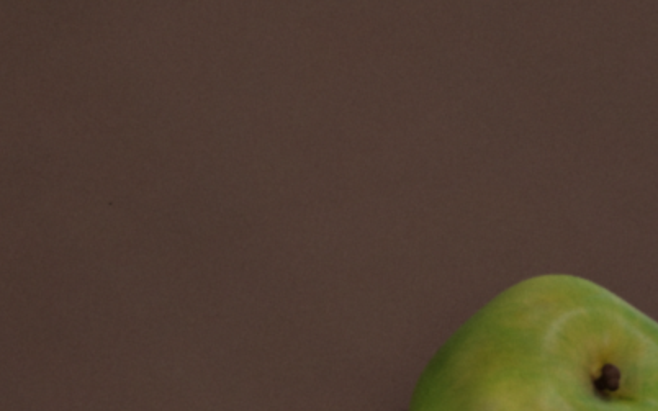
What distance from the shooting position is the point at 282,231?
3.393 feet

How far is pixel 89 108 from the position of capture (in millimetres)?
1028

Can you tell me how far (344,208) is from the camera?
3.455ft

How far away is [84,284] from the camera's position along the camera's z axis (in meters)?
0.983

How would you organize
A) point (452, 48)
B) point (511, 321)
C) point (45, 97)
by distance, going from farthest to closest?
point (452, 48) → point (45, 97) → point (511, 321)

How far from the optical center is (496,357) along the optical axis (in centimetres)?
95.3

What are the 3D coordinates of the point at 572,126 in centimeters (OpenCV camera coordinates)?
(7.8, -2.5, 112.8)

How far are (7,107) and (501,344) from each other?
0.165 metres

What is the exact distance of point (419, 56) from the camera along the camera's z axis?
1.114 m

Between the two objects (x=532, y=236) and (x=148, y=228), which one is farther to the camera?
(x=532, y=236)

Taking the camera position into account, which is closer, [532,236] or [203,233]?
[203,233]

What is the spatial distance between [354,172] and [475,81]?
0.239 feet

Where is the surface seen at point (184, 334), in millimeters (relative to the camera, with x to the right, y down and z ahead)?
(-41, 36, 989)

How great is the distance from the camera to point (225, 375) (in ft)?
3.238

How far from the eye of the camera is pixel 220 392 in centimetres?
98.2

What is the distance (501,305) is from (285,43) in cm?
15.4

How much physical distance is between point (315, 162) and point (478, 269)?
0.059 metres

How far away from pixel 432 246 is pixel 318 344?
6.6 cm

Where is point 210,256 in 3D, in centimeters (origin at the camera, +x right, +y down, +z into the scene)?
(-3.4, 1.5, 101.4)

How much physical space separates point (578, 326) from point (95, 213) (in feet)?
0.472

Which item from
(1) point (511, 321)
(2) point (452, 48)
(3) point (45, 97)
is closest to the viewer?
(1) point (511, 321)

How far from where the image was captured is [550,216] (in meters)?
1.095
